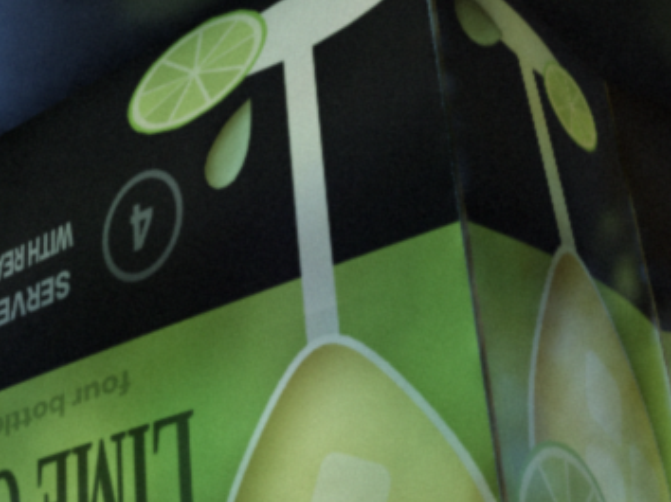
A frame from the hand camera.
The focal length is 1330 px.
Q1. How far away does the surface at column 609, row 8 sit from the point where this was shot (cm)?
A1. about 16.3 cm

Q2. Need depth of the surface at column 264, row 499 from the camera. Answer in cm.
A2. about 12.7 cm

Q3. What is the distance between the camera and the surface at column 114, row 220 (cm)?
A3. about 15.0 cm

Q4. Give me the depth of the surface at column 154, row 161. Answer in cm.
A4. about 14.9 cm

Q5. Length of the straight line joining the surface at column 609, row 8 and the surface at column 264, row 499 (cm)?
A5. about 7.5 cm

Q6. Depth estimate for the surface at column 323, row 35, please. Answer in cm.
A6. about 13.8 cm

